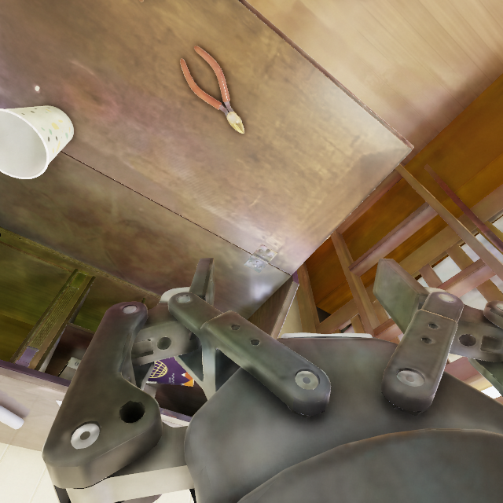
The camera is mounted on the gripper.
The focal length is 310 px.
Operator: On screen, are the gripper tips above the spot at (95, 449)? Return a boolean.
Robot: true
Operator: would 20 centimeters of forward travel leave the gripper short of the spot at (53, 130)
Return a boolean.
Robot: true
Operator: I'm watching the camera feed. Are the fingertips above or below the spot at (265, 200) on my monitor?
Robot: below
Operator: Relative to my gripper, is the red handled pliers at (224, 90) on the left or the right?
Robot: left
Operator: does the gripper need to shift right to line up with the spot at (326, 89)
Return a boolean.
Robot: true
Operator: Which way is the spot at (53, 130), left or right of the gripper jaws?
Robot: left
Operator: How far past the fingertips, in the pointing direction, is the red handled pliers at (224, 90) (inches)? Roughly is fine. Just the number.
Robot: 14
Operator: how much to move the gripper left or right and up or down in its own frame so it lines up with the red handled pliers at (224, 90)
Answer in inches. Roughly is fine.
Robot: left 2 / up 5
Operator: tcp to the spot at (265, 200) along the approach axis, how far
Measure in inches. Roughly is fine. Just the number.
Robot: 16
